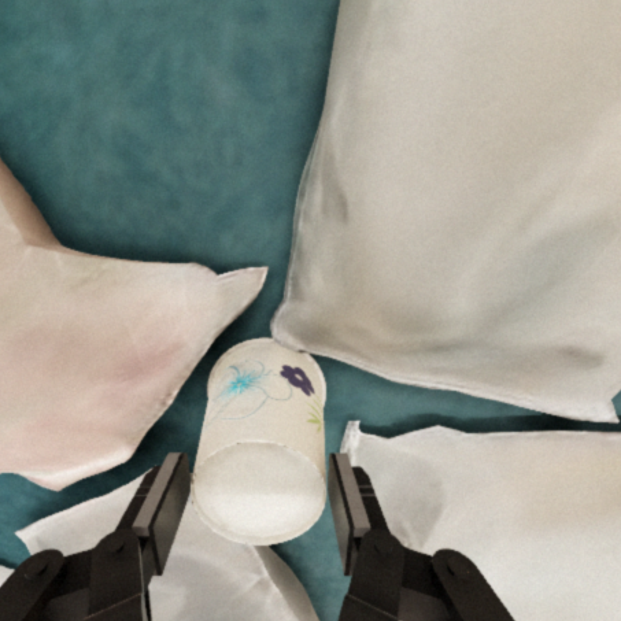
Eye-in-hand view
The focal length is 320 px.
Looking through the camera, pixel (546, 374) is about 18.3 cm away.
The camera is separated from the white paper cup located at (251, 454) by 11.2 cm.
Pixel (50, 121) is at a depth of 14.6 cm.
In camera coordinates, pixel (373, 59) has a depth of 12.0 cm.
The picture puts pixel (363, 446) at a depth of 19.8 cm.
